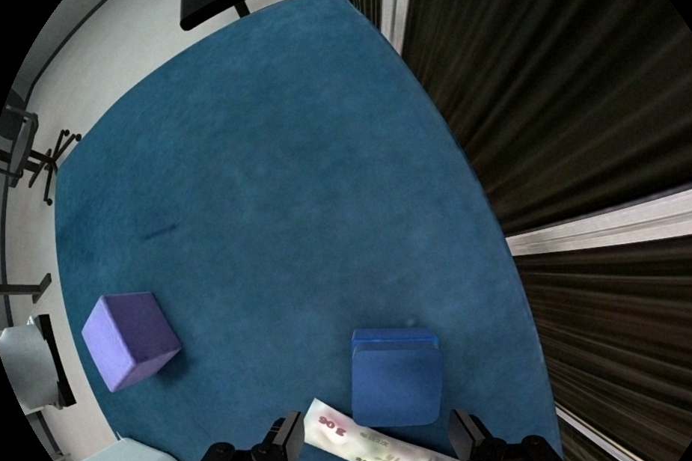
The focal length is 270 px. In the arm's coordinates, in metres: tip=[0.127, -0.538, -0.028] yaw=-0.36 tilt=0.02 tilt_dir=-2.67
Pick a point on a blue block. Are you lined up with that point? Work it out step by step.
Blue block: pixel (399, 385)
Spot straight below the gripper: (376, 405)
Gap right in the image ≈ 0.015 m
Gap up in the image ≈ 0.014 m
Image right, in the arm's axes = (cos(yaw), sin(yaw)) = (cos(-0.36), sin(-0.36)) = (0.936, -0.352)
Image up, in the arm's axes = (-sin(yaw), cos(yaw)) = (0.352, 0.936)
Move = gap right × image right + gap up × image up = 0.015 × (0.936, -0.352) + 0.014 × (0.352, 0.936) = (0.019, 0.008) m
New position = tip + move = (0.127, -0.538) + (0.019, 0.008) = (0.146, -0.530) m
Distance to move = √(0.019² + 0.008²) = 0.021 m
Lined up (within 0.02 m)? 0.021 ≥ 0.02, so no
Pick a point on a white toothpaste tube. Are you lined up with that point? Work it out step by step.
White toothpaste tube: pixel (328, 420)
Spot straight below the gripper: (376, 405)
Gap right in the image ≈ -0.041 m
Gap up in the image ≈ -0.047 m
Image right, in the arm's axes = (cos(yaw), sin(yaw)) = (cos(-0.36), sin(-0.36)) = (0.936, -0.352)
Image up, in the arm's axes = (-sin(yaw), cos(yaw)) = (0.352, 0.936)
Move = gap right × image right + gap up × image up = -0.041 × (0.936, -0.352) + (-0.047) × (0.352, 0.936) = (-0.055, -0.030) m
New position = tip + move = (0.127, -0.538) + (-0.055, -0.030) = (0.072, -0.568) m
Distance to move = √((-0.055)² + (-0.030)²) = 0.063 m
Lined up (within 0.02 m)? 0.063 ≥ 0.02, so no
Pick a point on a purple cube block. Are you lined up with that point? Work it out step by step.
Purple cube block: pixel (130, 354)
Spot straight below the gripper: (376, 405)
Gap right in the image ≈ -0.198 m
Gap up in the image ≈ 0.015 m
Image right, in the arm's axes = (cos(yaw), sin(yaw)) = (cos(-0.36), sin(-0.36)) = (0.936, -0.352)
Image up, in the arm's axes = (-sin(yaw), cos(yaw)) = (0.352, 0.936)
Move = gap right × image right + gap up × image up = -0.198 × (0.936, -0.352) + 0.015 × (0.352, 0.936) = (-0.180, 0.084) m
New position = tip + move = (0.127, -0.538) + (-0.180, 0.084) = (-0.053, -0.454) m
Distance to move = √((-0.180)² + 0.084²) = 0.199 m
Lined up (within 0.02 m)? 0.199 ≥ 0.02, so no
